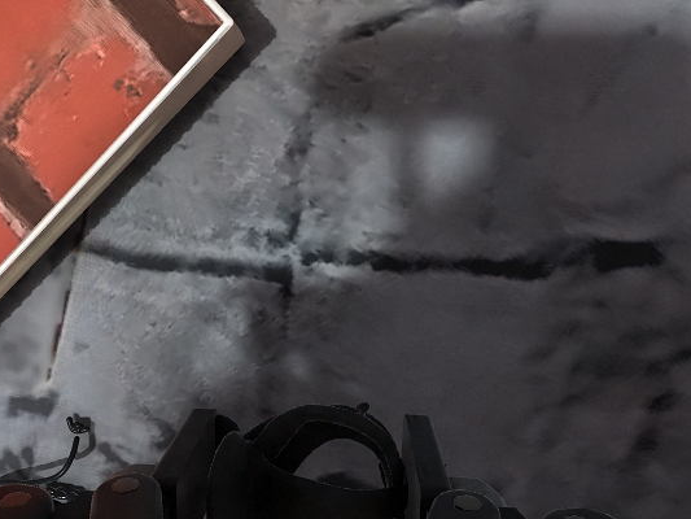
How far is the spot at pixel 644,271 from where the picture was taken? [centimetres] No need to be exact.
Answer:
Close to 23 centimetres.
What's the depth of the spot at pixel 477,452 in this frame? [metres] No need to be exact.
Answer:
It's about 0.25 metres away.
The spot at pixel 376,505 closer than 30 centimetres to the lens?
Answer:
Yes
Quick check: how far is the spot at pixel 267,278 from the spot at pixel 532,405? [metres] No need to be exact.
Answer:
Best guess: 0.12 metres.
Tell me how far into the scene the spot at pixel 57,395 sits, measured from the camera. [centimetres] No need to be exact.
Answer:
It's roughly 25 centimetres from the lens.
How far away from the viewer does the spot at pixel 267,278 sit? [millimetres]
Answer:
The spot at pixel 267,278 sits about 242 millimetres away.
